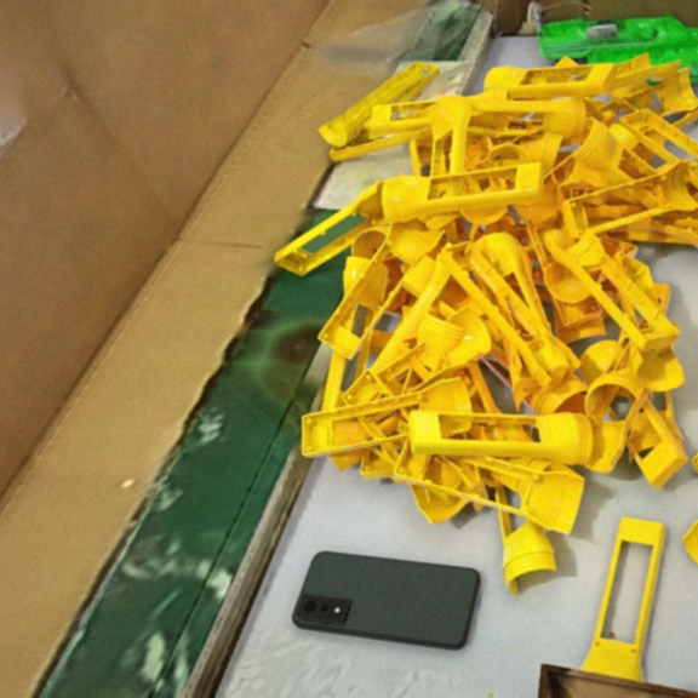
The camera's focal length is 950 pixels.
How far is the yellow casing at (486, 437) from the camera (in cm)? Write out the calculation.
Physical span ≈ 16.4 cm
Edges: (409, 436), (592, 439)
Span in the image = √((592 − 409)² + (439 − 436)²) = 183 px
Depth = focal length × physical span ÷ span in the image = 950 × 16.4 ÷ 183 = 85.1 cm
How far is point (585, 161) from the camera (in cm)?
97.7
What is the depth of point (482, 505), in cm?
87.3
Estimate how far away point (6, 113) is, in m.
0.92
